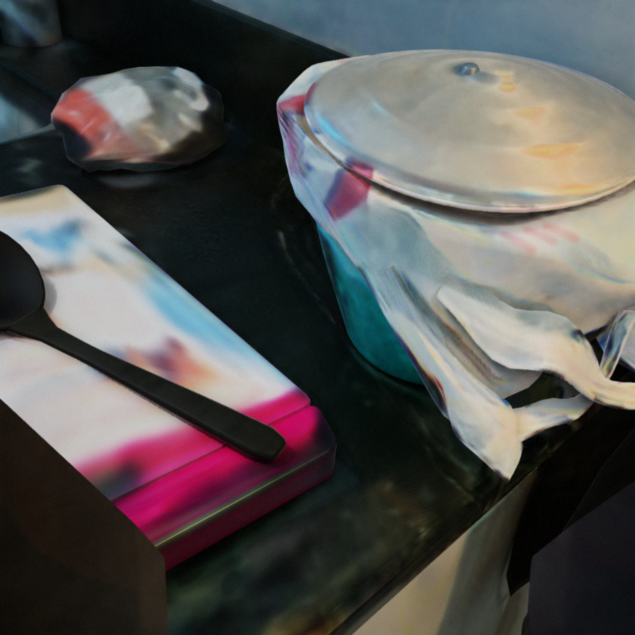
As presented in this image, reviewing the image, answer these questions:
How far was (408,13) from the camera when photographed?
0.552 metres

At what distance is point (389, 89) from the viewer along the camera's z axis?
372 millimetres

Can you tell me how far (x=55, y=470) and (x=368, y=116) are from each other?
1.046ft

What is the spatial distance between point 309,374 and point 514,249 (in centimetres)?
17.6

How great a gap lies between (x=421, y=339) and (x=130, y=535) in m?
0.261

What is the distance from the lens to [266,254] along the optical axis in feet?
1.826

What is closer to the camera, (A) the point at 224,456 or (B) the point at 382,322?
(A) the point at 224,456

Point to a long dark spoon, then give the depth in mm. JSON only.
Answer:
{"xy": [215, 421], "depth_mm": 376}

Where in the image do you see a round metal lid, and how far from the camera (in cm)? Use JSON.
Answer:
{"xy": [468, 116], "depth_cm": 34.6}

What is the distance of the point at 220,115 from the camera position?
67.8 centimetres

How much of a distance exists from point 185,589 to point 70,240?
277mm

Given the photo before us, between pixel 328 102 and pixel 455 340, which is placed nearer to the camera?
pixel 455 340

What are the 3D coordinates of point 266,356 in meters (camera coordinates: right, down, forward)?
(-0.032, 0.025, 0.464)

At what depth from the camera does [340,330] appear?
49.0 cm

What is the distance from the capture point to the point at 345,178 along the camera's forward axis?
33.8 cm

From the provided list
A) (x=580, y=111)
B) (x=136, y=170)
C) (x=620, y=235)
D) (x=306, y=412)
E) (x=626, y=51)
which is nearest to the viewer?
(x=620, y=235)

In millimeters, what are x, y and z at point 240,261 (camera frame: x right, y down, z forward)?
(-57, -42, 547)

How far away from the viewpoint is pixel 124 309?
0.456 m

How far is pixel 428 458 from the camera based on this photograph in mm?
405
